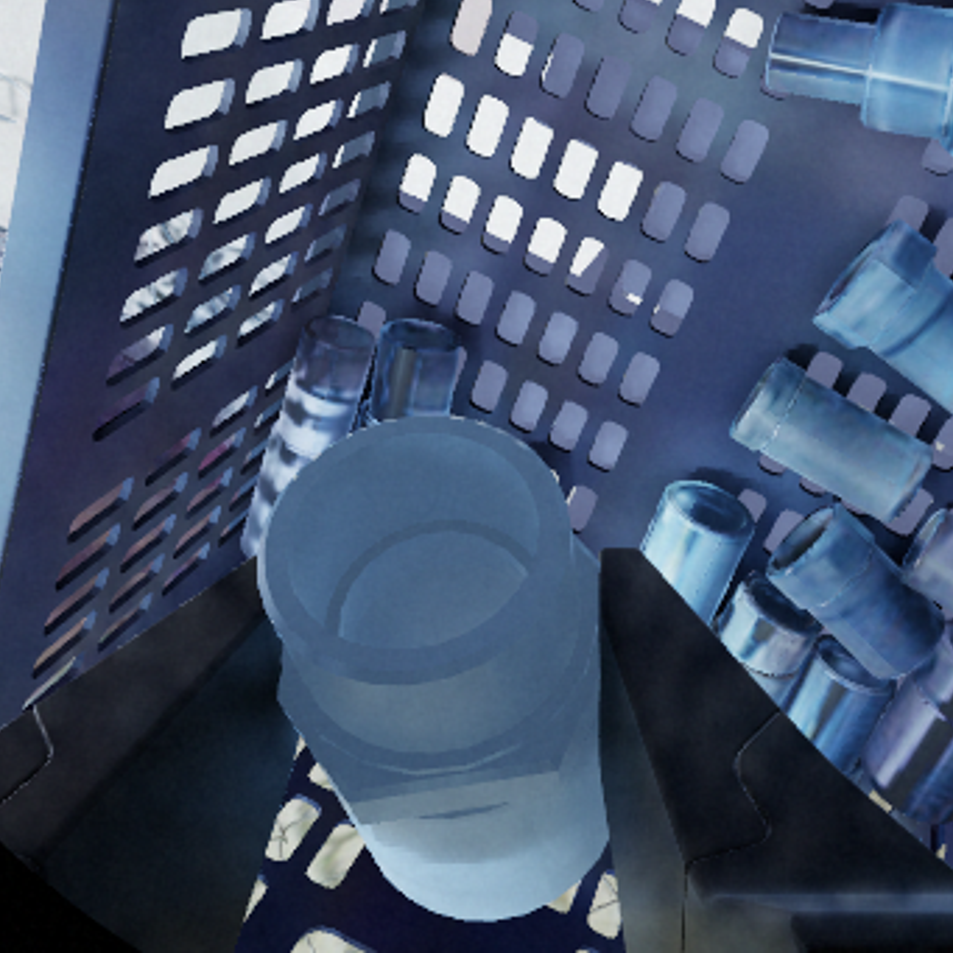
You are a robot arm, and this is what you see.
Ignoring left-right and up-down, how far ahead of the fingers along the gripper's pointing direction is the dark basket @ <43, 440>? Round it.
15 centimetres
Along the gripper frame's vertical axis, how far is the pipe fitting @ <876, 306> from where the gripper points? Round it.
down by 6 centimetres
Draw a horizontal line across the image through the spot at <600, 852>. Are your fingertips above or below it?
above
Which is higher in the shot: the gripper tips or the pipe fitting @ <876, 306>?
the pipe fitting @ <876, 306>
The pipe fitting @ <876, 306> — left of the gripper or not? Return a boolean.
false
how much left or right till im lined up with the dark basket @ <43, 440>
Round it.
left by 11 centimetres
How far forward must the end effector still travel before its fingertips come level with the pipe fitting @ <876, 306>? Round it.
23 centimetres
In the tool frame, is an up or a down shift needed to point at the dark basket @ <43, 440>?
down
